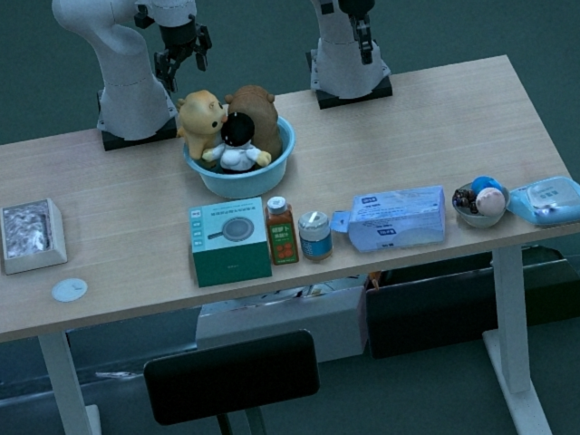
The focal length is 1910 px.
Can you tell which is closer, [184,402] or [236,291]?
[184,402]

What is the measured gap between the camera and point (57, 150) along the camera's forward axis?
438.5cm

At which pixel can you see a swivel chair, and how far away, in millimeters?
[288, 363], 3515 millimeters

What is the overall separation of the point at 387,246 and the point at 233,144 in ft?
1.336

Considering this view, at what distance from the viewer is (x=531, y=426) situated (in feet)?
14.940

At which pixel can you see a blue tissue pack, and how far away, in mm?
(393, 220), 3910 mm

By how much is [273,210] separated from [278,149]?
31.5 centimetres

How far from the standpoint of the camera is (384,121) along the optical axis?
4310mm

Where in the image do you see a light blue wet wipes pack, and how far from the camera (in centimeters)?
(568, 202), 393.4 centimeters

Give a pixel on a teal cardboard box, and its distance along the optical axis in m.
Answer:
(242, 257), 3.903 m

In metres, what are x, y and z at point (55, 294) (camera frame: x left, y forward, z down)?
(0.487, 3.981, 0.159)

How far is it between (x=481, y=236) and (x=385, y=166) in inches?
13.11

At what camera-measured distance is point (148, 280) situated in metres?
3.981

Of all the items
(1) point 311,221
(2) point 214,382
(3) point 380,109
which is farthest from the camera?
(3) point 380,109

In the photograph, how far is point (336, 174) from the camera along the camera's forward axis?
164.61 inches

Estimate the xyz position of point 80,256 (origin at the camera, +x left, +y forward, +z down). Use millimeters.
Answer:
(446, 4071, 84)

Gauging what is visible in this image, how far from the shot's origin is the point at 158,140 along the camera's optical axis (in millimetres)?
4360

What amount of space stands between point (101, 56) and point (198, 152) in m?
0.327

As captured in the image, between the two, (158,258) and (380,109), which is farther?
(380,109)

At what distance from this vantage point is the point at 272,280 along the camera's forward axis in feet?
12.893

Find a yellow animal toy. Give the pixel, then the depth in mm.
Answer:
(199, 135), 4099 mm

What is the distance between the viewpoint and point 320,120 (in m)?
4.345
